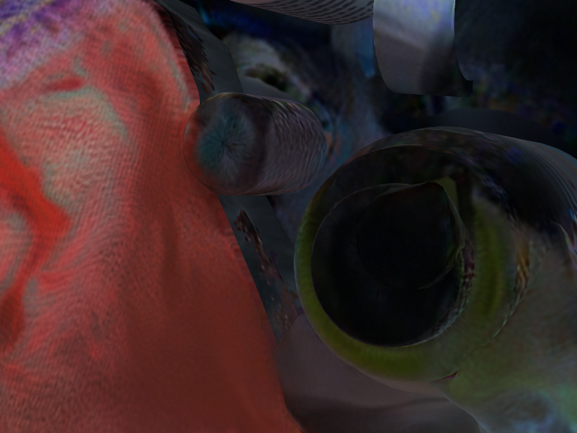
measured distance the spot at (x=43, y=52) to the spot at (x=392, y=409) (cm): 12.7
the spot at (x=145, y=251) camera distance (cm): 42.1
depth at the spot at (x=303, y=237) (cm): 35.7
distance camera to the spot at (x=147, y=72) (cm): 41.7
